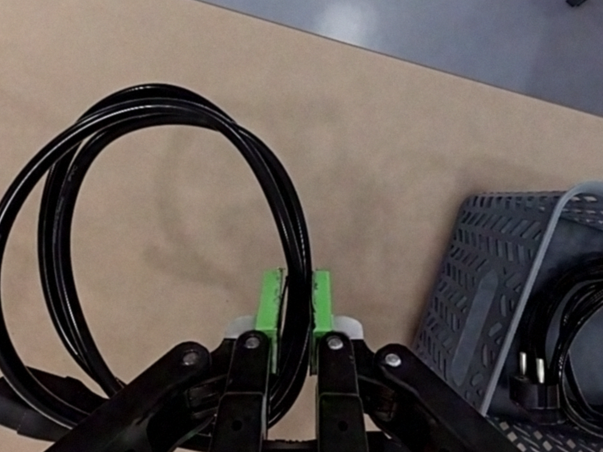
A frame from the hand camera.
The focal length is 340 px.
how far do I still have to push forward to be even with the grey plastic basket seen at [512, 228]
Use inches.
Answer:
2.7
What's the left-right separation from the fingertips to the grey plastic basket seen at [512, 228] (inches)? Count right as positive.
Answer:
5.7
